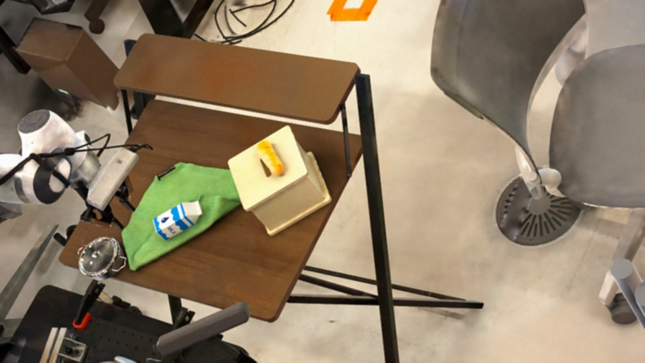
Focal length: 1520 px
1. Give me the depth of the silver pot @ (109, 271). Reply in plain English.
3.27 m.
2. How far away does the bread loaf @ (277, 166) sit from the point where this was shot? Reply in plain English.
That's 3.05 m.
3. depth from camera for the wooden box @ (257, 183)
Reply in plain English.
I'd say 3.09 m.
4. Could you estimate how far the point at (85, 298) is from the camera? Reply in plain English.
Around 3.19 m.
5. Q: distance between the wooden box @ (257, 183) and the silver pot @ (109, 271)? Reply in plain English.
Approximately 0.42 m.
6. Of the point at (121, 340) and the point at (349, 212), which is a longer way from the camera? Reply in plain English.
The point at (349, 212) is the more distant one.
7. From the viewpoint of this shot, is the point at (258, 311) under 1 m away? Return a boolean.
false
